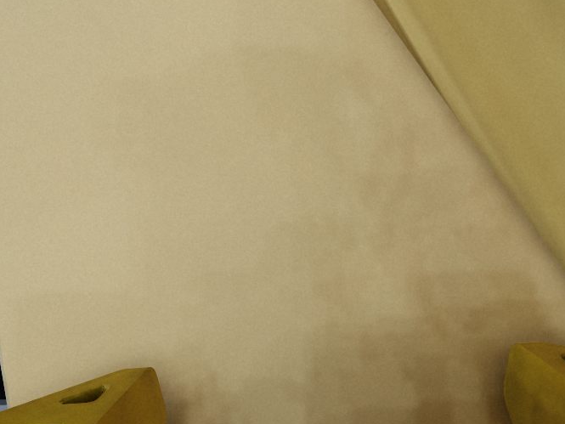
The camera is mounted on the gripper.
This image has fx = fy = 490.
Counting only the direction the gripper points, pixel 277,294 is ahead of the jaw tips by 3 centimetres.
